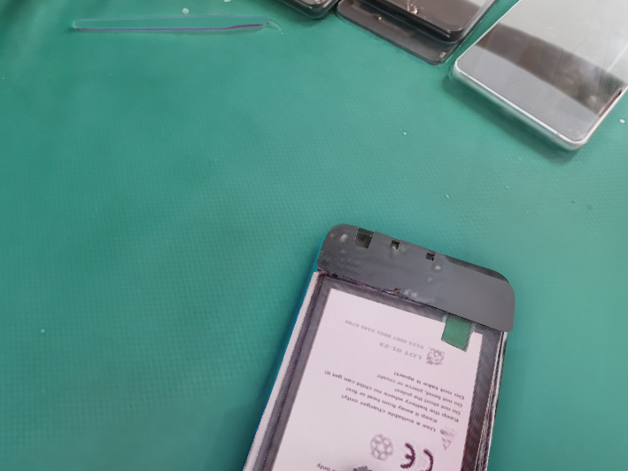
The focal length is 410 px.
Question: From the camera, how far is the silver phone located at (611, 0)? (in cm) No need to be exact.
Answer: 24 centimeters

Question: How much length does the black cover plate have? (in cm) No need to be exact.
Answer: 7 centimeters

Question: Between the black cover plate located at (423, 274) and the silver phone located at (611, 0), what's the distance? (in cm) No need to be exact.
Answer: 21 centimeters

